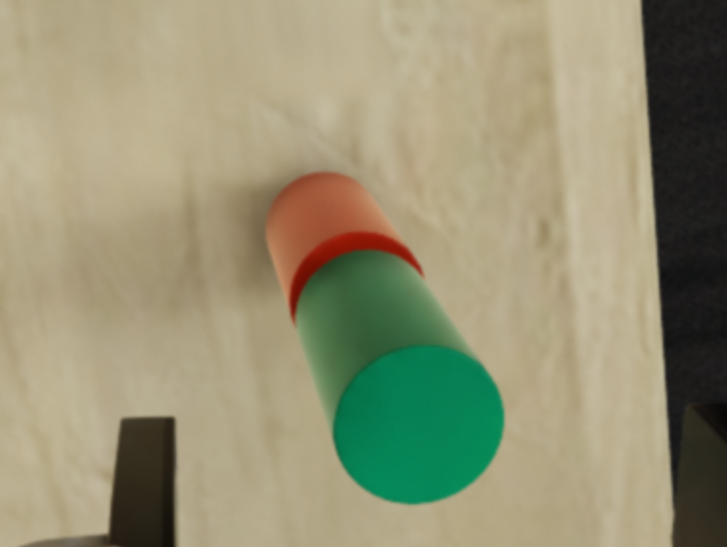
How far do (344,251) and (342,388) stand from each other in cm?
5.9

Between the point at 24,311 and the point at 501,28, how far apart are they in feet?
0.455

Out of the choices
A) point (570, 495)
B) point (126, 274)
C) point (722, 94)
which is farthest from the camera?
point (722, 94)

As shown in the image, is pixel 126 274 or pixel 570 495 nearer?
pixel 126 274

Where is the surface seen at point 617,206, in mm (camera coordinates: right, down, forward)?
(65, -17, 347)

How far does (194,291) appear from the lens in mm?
335

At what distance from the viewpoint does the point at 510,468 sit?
1.195 ft

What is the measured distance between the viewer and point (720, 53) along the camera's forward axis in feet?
4.150

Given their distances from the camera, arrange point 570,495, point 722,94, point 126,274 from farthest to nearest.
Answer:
point 722,94 → point 570,495 → point 126,274

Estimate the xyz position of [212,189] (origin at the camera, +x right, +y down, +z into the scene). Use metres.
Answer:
(-0.038, -0.021, 0.329)

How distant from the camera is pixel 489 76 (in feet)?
1.088

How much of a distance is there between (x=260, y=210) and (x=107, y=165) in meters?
0.040

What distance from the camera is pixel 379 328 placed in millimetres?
230

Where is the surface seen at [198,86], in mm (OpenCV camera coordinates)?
(-40, -46, 321)

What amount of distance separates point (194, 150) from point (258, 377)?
0.063 meters

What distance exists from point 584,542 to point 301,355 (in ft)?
0.326

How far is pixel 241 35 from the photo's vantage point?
0.319 m

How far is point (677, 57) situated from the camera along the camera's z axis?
4.132 feet

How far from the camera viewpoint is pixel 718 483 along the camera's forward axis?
0.524 feet

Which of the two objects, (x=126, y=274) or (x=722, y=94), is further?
(x=722, y=94)

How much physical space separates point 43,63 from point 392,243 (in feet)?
0.331

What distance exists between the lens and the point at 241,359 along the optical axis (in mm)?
343
